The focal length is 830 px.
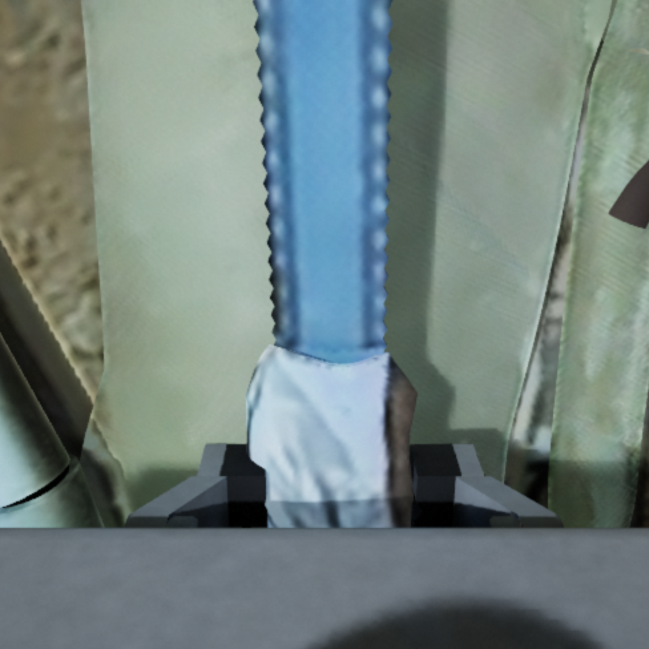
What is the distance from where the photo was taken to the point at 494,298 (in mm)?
234

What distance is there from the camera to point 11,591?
126 mm

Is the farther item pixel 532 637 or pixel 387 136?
pixel 387 136

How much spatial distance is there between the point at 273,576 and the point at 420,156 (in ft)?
0.399

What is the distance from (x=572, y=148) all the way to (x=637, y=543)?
121 mm

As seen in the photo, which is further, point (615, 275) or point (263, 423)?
point (615, 275)

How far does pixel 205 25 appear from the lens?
205 mm

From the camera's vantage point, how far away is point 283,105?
0.153 m

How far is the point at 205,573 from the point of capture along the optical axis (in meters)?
0.130

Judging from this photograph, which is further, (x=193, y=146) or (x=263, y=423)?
(x=193, y=146)

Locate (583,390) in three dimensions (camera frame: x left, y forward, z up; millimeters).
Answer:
(-82, 265, -21)

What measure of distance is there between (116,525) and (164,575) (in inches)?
5.93

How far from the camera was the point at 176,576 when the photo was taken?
130 mm

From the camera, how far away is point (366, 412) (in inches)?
6.88

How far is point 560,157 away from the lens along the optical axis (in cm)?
22.4

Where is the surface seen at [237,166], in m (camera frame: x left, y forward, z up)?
(0.022, 0.215, 0.040)
